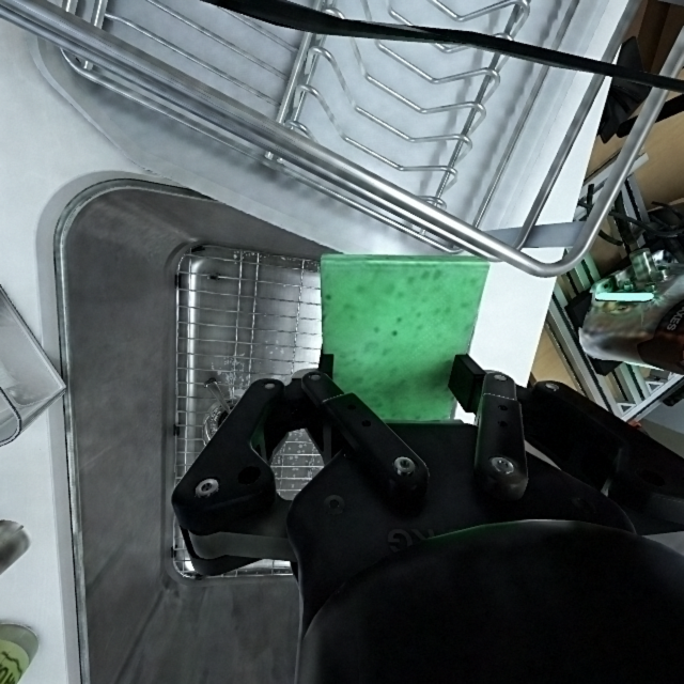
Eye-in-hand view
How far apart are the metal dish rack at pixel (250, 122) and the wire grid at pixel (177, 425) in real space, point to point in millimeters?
518 mm
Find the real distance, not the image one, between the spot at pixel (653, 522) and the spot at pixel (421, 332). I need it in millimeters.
95 mm
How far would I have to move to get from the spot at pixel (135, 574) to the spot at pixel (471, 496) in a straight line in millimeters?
612 mm
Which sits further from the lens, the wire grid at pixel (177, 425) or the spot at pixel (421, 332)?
the wire grid at pixel (177, 425)
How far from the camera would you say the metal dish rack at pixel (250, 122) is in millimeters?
130 mm
